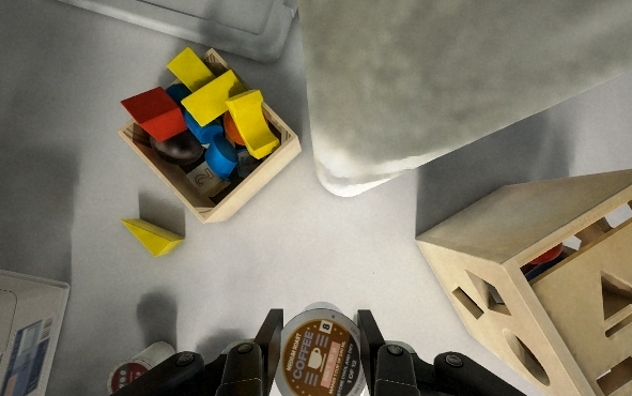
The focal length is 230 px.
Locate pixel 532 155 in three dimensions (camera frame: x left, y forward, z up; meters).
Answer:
(-0.288, 0.300, 0.056)

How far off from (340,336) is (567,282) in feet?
0.580

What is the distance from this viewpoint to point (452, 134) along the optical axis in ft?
0.216

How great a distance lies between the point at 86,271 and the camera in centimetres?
29.8

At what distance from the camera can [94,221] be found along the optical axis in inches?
11.84

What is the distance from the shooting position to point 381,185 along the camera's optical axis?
0.300 m

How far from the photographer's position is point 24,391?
26.0cm

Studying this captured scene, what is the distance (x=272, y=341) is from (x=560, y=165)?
0.412 m

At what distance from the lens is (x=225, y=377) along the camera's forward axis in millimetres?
72

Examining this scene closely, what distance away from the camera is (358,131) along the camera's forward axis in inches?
3.23

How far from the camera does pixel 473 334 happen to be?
0.907 ft

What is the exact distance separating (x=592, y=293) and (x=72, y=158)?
0.546 meters

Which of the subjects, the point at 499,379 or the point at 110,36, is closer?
the point at 499,379

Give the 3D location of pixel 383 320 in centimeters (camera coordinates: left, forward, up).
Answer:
(-8.6, 29.1, -15.5)

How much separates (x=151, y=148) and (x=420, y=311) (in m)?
0.380

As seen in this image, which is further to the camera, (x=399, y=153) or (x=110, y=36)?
(x=110, y=36)
